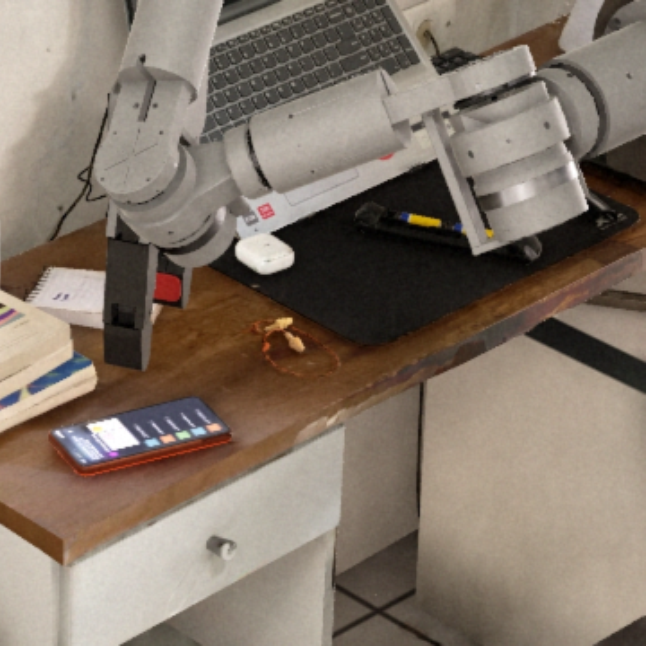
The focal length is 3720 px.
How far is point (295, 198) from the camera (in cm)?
404.0
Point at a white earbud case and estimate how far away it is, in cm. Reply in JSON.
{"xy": [277, 259], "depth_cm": 392.5}
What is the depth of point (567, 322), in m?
4.34
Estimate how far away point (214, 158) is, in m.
3.27
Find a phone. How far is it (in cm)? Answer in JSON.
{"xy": [104, 444], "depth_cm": 362.2}
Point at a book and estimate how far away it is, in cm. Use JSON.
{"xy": [29, 413], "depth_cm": 368.3}
